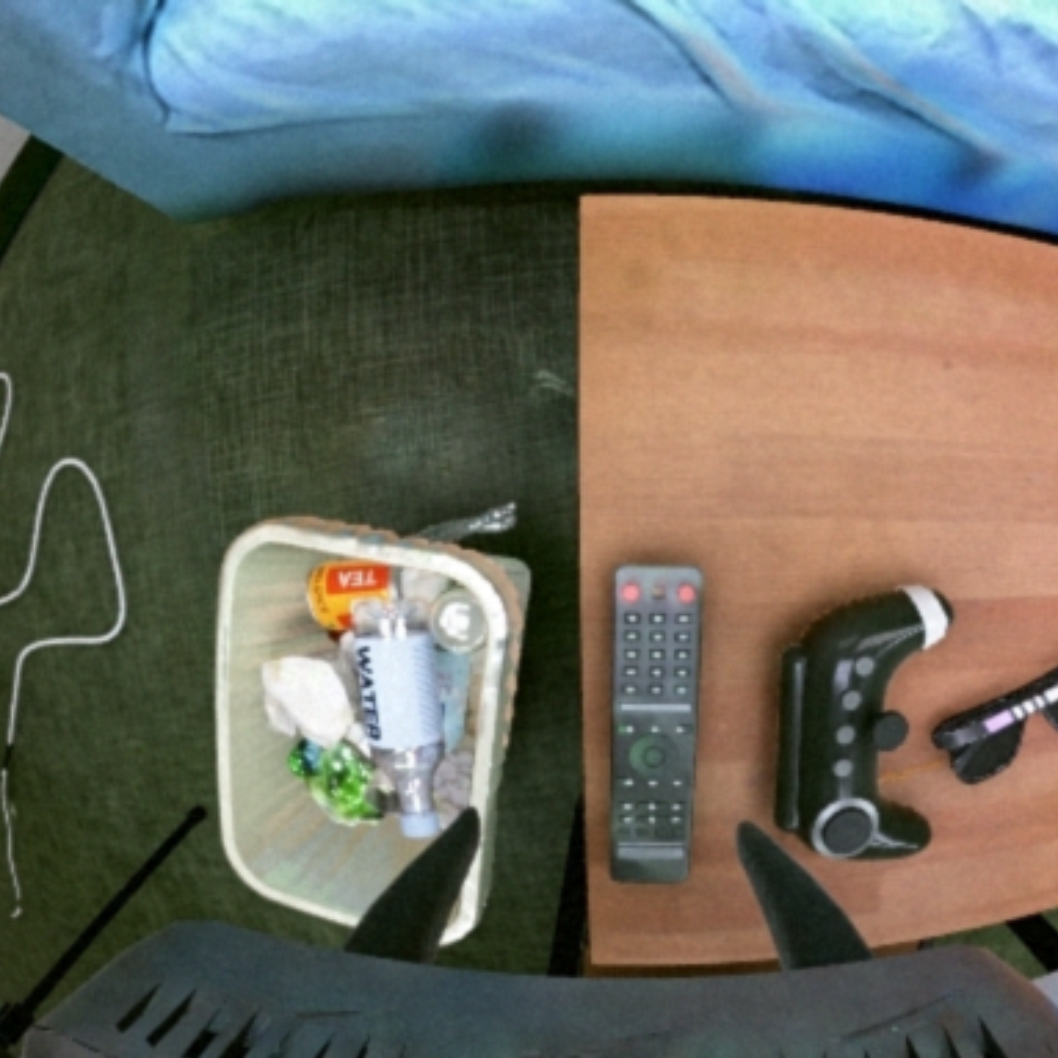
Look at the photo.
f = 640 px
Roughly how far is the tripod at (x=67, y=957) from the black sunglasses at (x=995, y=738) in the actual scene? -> roughly 1.003 m
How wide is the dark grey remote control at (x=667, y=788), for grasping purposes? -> roughly 0.044 m
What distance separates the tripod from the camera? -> roughly 0.452 m
